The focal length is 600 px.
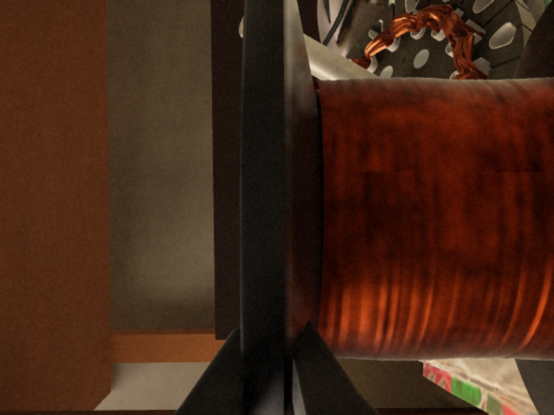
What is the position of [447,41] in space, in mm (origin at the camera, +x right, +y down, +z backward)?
(71, -69, -248)

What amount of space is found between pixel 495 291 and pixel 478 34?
14.9cm

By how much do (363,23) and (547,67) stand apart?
0.567m

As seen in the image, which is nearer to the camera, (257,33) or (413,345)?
(257,33)

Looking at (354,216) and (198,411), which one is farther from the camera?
(354,216)

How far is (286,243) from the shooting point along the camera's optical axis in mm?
84

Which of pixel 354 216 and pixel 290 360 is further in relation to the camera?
pixel 354 216

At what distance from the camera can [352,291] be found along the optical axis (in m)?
0.114

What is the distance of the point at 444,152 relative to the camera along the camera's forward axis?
113 millimetres

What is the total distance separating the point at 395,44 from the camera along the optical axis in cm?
27.5

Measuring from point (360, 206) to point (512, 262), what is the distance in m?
0.030

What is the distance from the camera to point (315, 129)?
113 millimetres

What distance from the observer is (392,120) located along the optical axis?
117 millimetres

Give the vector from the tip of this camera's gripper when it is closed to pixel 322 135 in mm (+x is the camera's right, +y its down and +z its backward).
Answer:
(10, -41, -6)

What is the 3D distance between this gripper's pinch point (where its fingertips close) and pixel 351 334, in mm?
18

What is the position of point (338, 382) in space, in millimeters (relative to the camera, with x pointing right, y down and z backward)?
(8, 23, -79)

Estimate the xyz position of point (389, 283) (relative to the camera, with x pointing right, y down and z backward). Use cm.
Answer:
(2.1, 1.4, -11.3)

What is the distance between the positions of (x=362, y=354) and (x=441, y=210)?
0.123ft

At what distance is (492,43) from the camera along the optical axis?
0.228 m

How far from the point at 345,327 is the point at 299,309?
0.093ft

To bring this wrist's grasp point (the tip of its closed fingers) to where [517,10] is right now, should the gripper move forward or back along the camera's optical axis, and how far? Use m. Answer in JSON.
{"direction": "forward", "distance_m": 0.109}

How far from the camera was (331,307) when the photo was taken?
11.6 centimetres

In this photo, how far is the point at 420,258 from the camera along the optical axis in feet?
0.366

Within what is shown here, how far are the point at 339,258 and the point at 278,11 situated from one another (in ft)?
0.150
